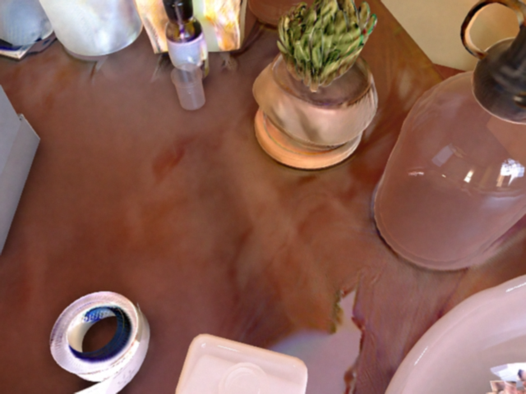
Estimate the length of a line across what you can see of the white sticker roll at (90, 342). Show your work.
Physical span ≈ 4.8 cm
Edge pixels: (50, 342), (148, 342)
Span in pixels = 148 - 50 = 98 px
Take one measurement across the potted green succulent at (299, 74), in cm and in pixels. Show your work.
Physical span ≈ 7.8 cm
Edge pixels: (258, 75), (372, 74)
Span in pixels = √((372 - 258)² + (75 - 74)²) = 114 px
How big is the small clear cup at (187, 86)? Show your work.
Physical span ≈ 3.5 cm
Edge pixels: (185, 63), (190, 109)
Span in pixels = √((190 - 185)² + (109 - 63)²) = 46 px
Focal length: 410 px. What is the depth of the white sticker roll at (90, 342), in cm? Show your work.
Distance = focal length · physical span / span in pixels = 410 · 4.8 / 98 = 20.1 cm
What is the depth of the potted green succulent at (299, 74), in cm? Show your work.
Distance = focal length · physical span / span in pixels = 410 · 7.8 / 114 = 28.1 cm
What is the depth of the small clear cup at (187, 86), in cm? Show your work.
Distance = focal length · physical span / span in pixels = 410 · 3.5 / 46 = 31.2 cm
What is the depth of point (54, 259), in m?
0.259
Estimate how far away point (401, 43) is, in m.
0.361
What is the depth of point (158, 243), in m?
0.263
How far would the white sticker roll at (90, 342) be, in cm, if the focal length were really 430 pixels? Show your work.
Distance = focal length · physical span / span in pixels = 430 · 4.8 / 98 = 21.1 cm
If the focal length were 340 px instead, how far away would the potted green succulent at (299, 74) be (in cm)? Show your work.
Distance = focal length · physical span / span in pixels = 340 · 7.8 / 114 = 23.3 cm
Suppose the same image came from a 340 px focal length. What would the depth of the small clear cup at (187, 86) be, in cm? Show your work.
Distance = focal length · physical span / span in pixels = 340 · 3.5 / 46 = 25.9 cm
